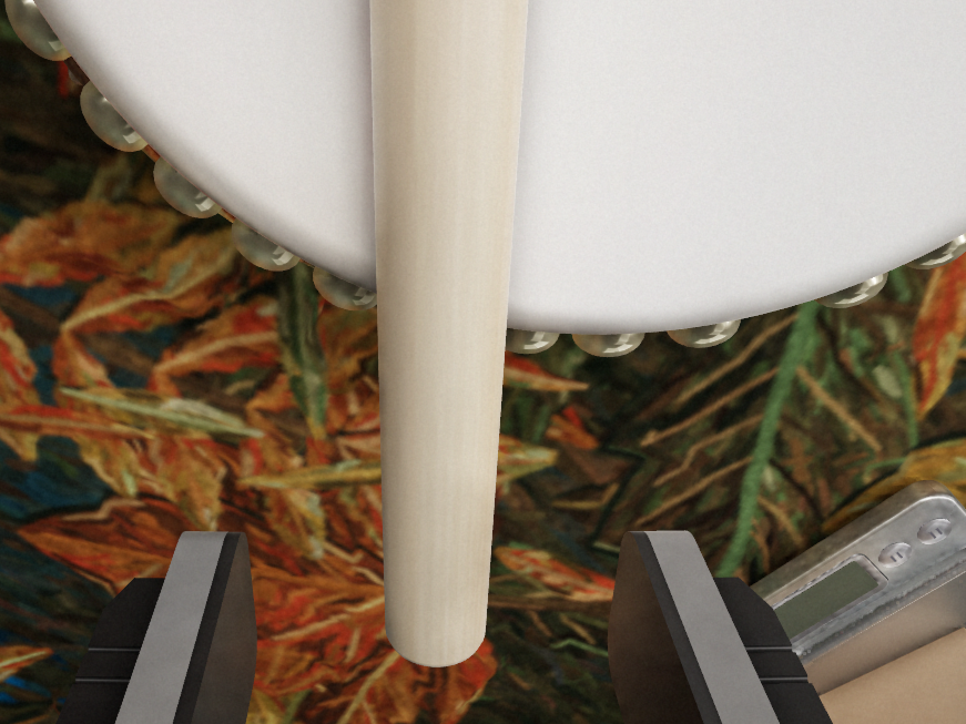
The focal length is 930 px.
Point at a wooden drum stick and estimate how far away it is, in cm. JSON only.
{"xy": [448, 458], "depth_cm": 11.5}
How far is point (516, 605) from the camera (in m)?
0.30
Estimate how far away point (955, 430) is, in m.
0.27
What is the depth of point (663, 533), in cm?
10.4
